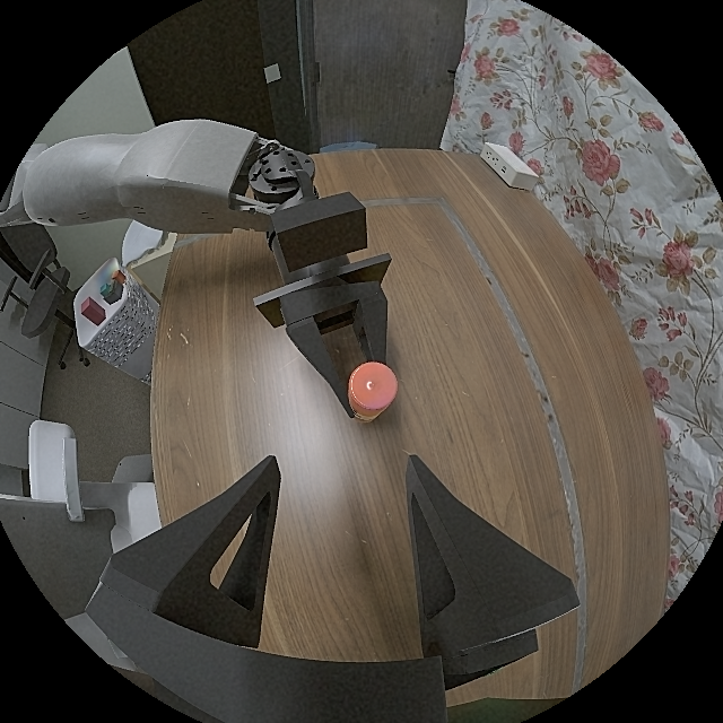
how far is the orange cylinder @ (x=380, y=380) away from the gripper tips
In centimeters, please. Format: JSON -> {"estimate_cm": 5.7}
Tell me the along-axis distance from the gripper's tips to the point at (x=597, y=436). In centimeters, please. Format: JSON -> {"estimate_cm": 11.1}
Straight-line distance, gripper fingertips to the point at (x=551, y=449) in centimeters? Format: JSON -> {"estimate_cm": 28.0}
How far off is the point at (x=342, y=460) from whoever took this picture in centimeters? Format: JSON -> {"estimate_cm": 24.7}
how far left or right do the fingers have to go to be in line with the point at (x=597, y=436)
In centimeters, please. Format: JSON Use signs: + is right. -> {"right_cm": 32.1}
